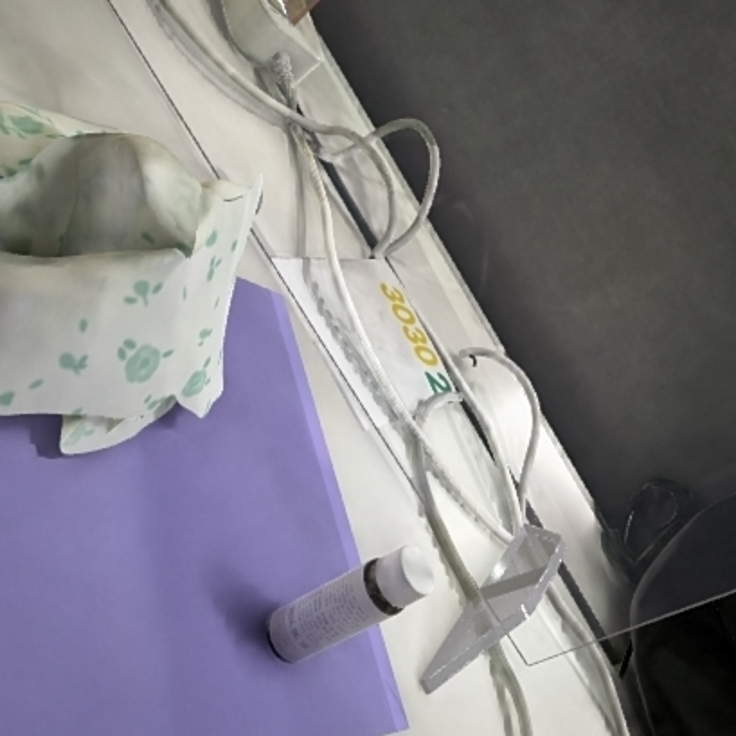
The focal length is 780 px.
[request] Can I get the width of the small bottle at (285, 630) (centimeters)?
[reply] 2.4cm
[request] How far is the small bottle at (285, 630) from the green patterned cloth at (126, 342) (centimeters)?
[reply] 13.4cm
